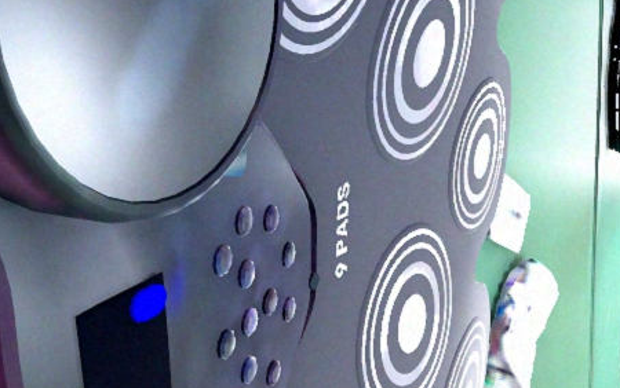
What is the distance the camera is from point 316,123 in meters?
0.24

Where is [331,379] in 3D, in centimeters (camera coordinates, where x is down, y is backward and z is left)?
(7.1, -28.2, -0.8)

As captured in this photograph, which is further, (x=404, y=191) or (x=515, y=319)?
(x=515, y=319)

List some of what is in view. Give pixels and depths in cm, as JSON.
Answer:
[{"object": "white crumpled packet", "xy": [540, 291], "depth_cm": 56.0}]

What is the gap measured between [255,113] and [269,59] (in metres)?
0.01

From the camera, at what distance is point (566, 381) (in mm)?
963

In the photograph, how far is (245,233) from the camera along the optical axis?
19.5cm

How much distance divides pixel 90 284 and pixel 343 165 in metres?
0.13

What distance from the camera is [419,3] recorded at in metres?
0.27

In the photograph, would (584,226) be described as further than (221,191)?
Yes

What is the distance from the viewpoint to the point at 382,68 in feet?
0.86

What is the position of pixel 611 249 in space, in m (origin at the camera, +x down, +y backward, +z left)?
(0.087, -1.118, -0.469)

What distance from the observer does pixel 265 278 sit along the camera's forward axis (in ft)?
0.70

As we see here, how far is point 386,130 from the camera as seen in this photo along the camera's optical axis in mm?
280

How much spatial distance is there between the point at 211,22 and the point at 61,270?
0.174ft

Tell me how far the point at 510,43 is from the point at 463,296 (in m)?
0.18

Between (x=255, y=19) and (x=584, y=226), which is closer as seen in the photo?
(x=255, y=19)

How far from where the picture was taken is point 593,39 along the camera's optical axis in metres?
0.71
